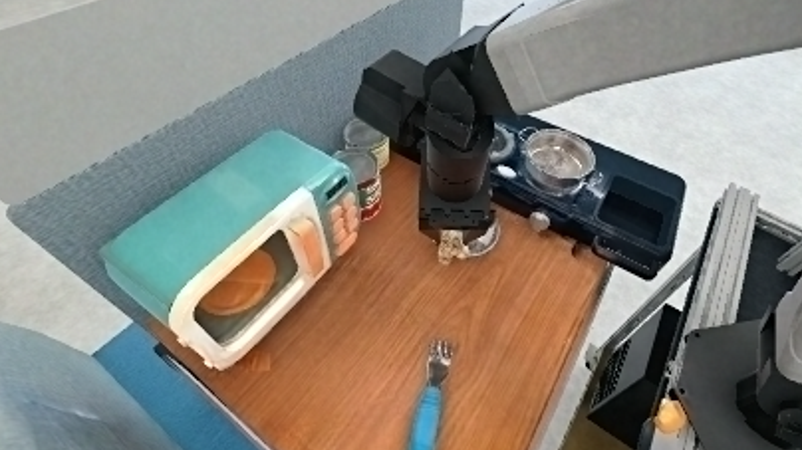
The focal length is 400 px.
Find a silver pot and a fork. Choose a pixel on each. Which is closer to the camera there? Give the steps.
Silver pot: pixel (570, 155), depth ≈ 60.6 cm
Fork: pixel (435, 379), depth ≈ 42.3 cm
Comparison: 42.3 < 60.6
Closer to the camera: fork
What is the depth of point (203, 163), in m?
0.42
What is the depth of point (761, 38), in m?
0.18
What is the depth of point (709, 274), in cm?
48.4
